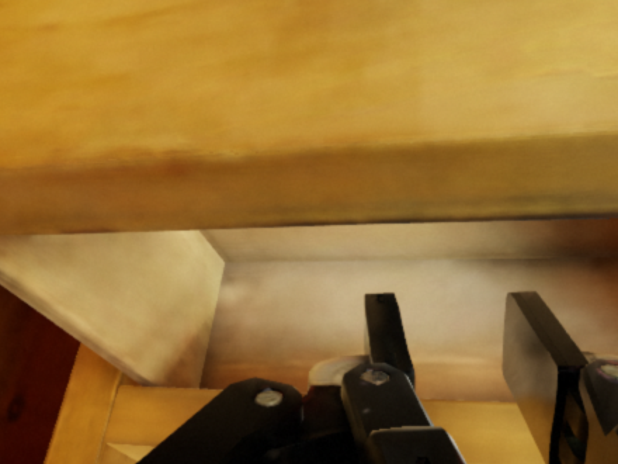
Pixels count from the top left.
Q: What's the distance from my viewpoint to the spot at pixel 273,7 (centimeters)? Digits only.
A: 11.3
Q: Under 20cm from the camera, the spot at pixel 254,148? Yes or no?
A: yes
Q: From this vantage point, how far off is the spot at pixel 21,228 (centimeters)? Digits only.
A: 12.7
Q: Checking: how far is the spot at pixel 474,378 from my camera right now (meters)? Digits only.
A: 0.225
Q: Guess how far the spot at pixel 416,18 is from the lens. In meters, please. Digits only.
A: 0.103
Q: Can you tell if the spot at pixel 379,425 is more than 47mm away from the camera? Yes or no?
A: yes
